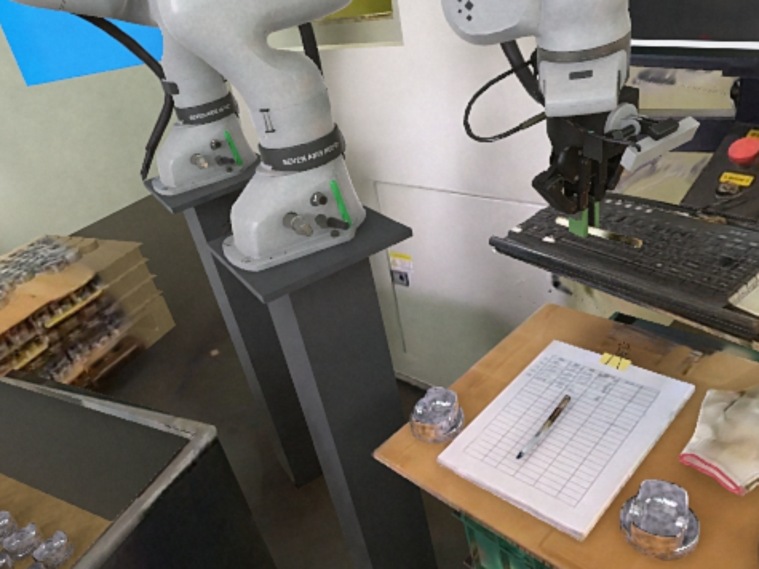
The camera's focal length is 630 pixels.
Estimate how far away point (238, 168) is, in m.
1.271
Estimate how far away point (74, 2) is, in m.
1.047
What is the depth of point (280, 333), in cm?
104.7
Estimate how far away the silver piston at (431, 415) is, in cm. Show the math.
Actual span: about 7.7 cm
Edge pixels: (411, 415), (462, 415)
Span in pixels = 462 - 411 = 51 px
Depth = focal length * actual span / span in pixels = 630 * 7.7 / 51 = 95.1 cm
